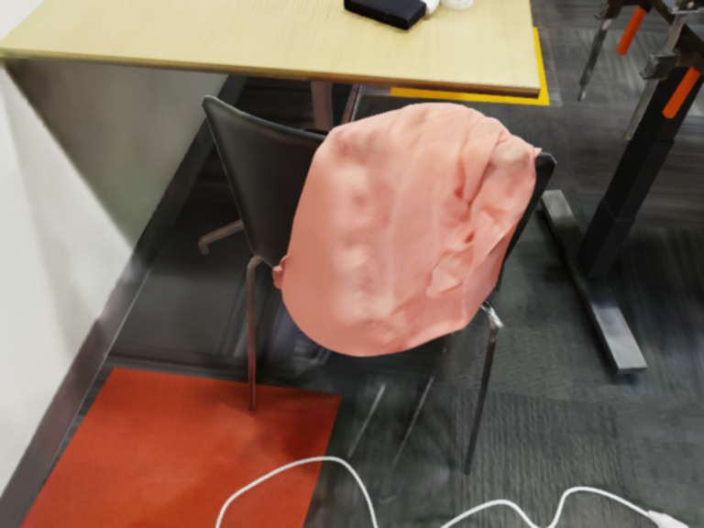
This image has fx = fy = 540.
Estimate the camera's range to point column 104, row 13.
About 993 mm.

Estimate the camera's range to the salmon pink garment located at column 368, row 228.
About 627 mm.

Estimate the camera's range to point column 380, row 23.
About 961 mm.

